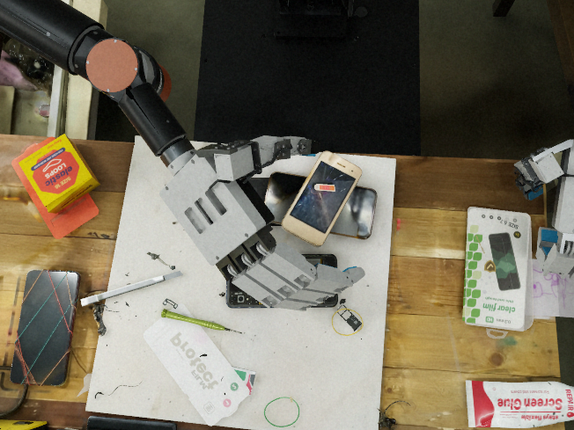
Please tell me the depth of the yellow rubber band box at (55,168) as seen from the camera. Round it.
87 cm
Please report the distance between the lens and the large white board at (120,385). Round it.
83 cm
Quick one: depth of the white glue tube at (521,397)? Round it.
79 cm
